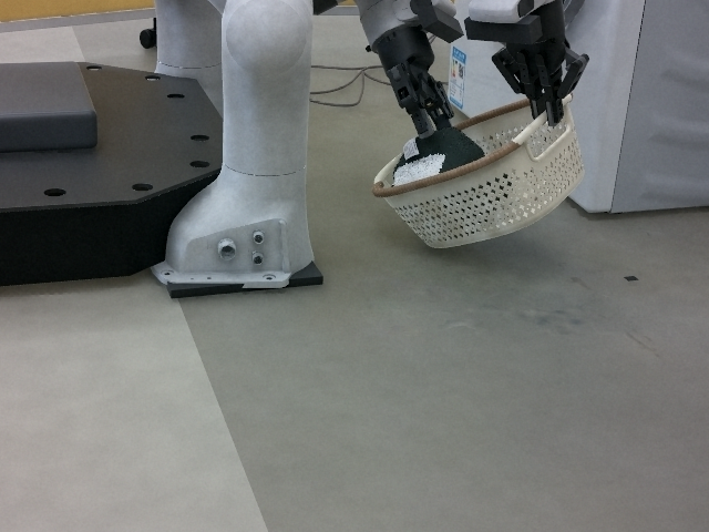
Would point (278, 482) be farther from the viewpoint than the laundry basket at (563, 157)? True or false?
=> False.
What depth would a depth sensor at the camera report for point (95, 129)? Answer in a sentence.
=> I'd estimate 157 centimeters.
At what distance from the camera does point (223, 490) appear? Tell me briefly.
=> Looks like 113 centimeters.
How far away does point (396, 243) sit from the point where this was shot? Answer in a sentence.
=> It's roughly 169 centimeters from the lens.
Could you work out the distance between point (208, 34) and the laundry basket at (563, 157)? Tell me briefly.
=> approx 67 centimeters
What depth does the camera see point (277, 93) at? Tell me briefly.
=> Looks like 142 centimeters.
distance point (223, 490) and point (474, 346)
Tell me briefly.
=> Close to 42 centimeters.
Camera distance of point (474, 346)? Answer in a sentence.
=> Point (474, 346) sits about 142 centimeters away.
